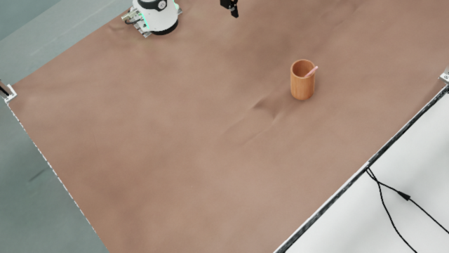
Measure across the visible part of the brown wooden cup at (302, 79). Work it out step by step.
Actual span ≈ 14.3 cm
Endpoints: (302, 59), (302, 99)
Span in pixels = 99 − 59 = 40 px
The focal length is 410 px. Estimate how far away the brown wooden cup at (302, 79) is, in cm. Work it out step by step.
Distance = focal length × actual span / span in pixels = 410 × 14.3 / 40 = 146.6 cm
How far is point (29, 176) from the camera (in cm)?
233.7
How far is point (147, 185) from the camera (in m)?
1.36
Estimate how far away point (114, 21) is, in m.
1.79
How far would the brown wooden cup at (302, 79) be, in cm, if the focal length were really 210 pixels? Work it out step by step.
Distance = focal length × actual span / span in pixels = 210 × 14.3 / 40 = 75.1 cm
